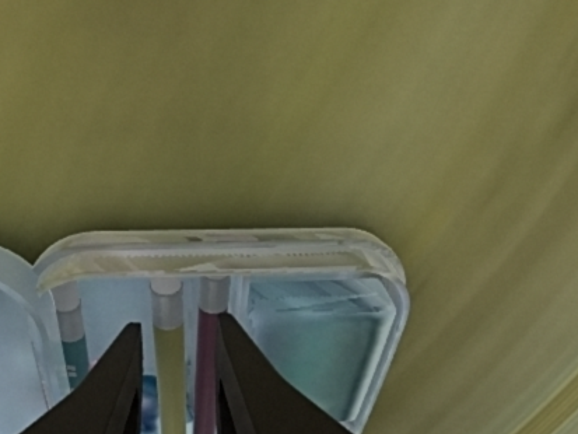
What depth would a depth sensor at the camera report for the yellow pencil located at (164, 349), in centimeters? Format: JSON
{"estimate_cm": 11.4}
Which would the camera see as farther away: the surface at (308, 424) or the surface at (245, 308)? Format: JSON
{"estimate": "surface at (245, 308)"}
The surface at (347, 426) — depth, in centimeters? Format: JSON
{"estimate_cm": 14.8}
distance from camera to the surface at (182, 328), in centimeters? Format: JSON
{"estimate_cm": 11.4}
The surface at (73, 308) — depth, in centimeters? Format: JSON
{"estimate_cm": 11.2}
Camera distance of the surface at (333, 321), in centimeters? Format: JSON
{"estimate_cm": 12.1}
